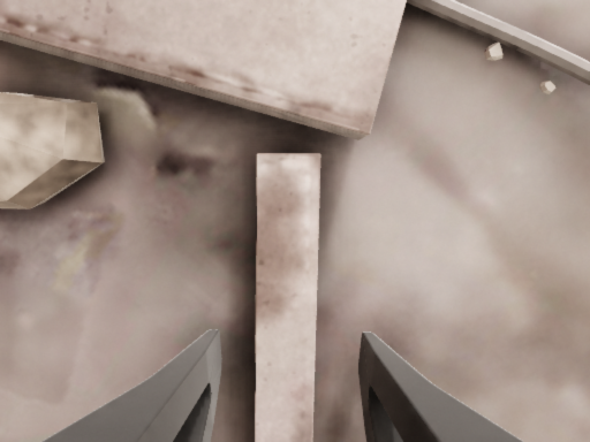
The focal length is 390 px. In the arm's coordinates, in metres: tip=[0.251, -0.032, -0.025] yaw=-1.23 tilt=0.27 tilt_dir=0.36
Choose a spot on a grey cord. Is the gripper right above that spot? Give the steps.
Grey cord: at (550, 58)
Going straight down, the gripper lands at: (290, 339)
Gap right in the picture ≈ 0.067 m
Gap up in the picture ≈ 0.082 m
Picture right, in the arm's axes = (cos(yaw), sin(yaw)) = (cos(-1.23), sin(-1.23)) = (0.334, -0.942)
Picture up, in the arm's axes = (-sin(yaw), cos(yaw)) = (0.942, 0.334)
Move = gap right * picture right + gap up * picture up = 0.067 * (0.334, -0.942) + 0.082 * (0.942, 0.334) = (0.100, -0.036) m
Target = tip + move = (0.251, -0.032) + (0.100, -0.036) = (0.351, -0.068) m
Length of the move = sqrt(0.100^2 + (-0.036)^2) = 0.106 m
Lined up (within 0.02 m)? 0.106 >= 0.02, so no
